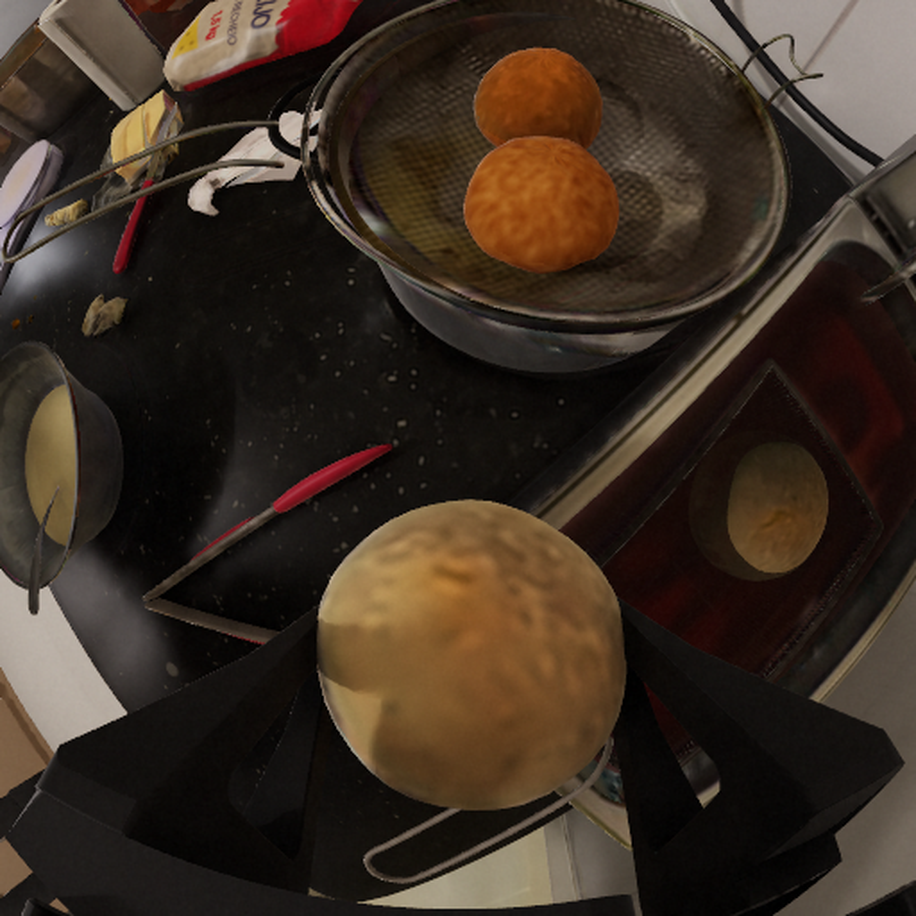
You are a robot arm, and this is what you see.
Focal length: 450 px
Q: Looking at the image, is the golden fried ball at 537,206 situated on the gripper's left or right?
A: Looks like right.
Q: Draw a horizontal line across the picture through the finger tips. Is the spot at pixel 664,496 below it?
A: No.
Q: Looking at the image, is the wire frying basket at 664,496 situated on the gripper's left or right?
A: Looks like right.
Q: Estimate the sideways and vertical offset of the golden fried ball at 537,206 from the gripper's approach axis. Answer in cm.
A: Move the gripper 3.2 cm to the right and 11.3 cm up.
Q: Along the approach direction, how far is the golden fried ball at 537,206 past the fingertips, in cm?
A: Still 12.6 cm.
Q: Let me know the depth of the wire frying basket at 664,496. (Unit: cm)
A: Close to 16.9 cm.
